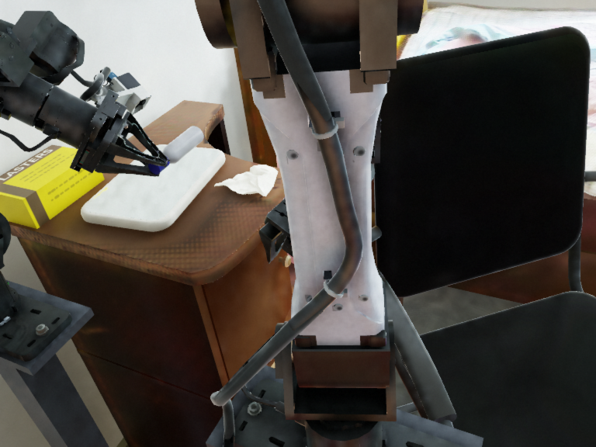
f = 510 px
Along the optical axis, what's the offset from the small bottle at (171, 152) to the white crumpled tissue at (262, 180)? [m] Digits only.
0.134
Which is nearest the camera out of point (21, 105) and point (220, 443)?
point (220, 443)
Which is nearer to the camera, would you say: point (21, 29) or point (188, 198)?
point (21, 29)
